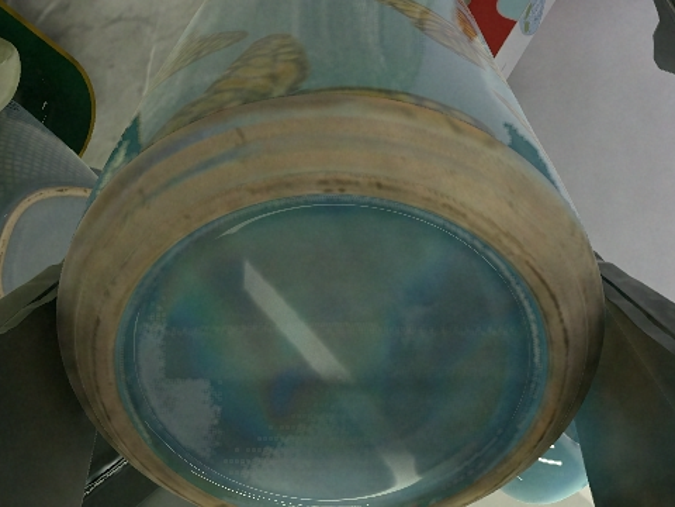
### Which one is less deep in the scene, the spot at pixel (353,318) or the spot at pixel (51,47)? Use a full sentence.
Weighing the spot at pixel (353,318) against the spot at pixel (51,47) for camera distance, the nearer is the spot at pixel (353,318).

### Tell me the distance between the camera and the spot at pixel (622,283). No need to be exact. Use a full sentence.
Looking through the camera, the spot at pixel (622,283) is about 12 cm away.

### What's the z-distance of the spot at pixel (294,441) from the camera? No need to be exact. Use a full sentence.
The spot at pixel (294,441) lies at roughly 13 cm from the camera.

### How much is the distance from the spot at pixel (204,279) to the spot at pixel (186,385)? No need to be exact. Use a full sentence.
The spot at pixel (186,385) lies at a distance from the spot at pixel (204,279) of about 2 cm.

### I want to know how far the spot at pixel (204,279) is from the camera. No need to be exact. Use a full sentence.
The spot at pixel (204,279) appears at a camera distance of 11 cm.

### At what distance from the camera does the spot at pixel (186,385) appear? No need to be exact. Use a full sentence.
The spot at pixel (186,385) appears at a camera distance of 12 cm.

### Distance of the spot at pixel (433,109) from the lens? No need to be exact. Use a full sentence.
From the lens, the spot at pixel (433,109) is about 10 cm away.

